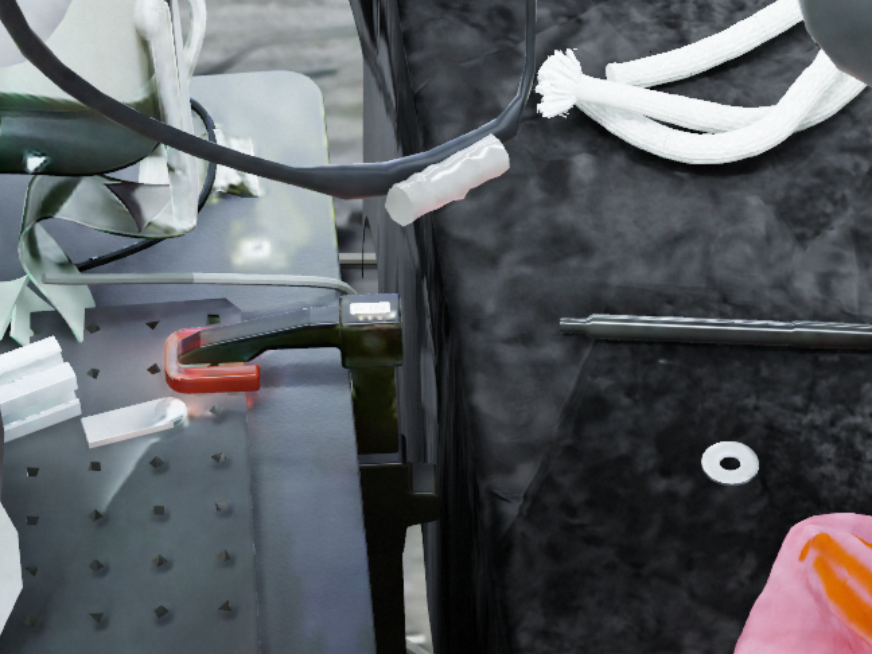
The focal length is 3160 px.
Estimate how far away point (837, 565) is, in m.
1.12
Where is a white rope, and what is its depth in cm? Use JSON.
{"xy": [569, 80], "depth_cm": 134.2}
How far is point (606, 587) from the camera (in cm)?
120.1
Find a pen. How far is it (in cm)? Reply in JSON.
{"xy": [630, 326], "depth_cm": 127.9}
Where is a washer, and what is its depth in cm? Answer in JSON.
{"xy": [731, 477], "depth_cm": 123.4}
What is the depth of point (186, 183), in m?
1.28
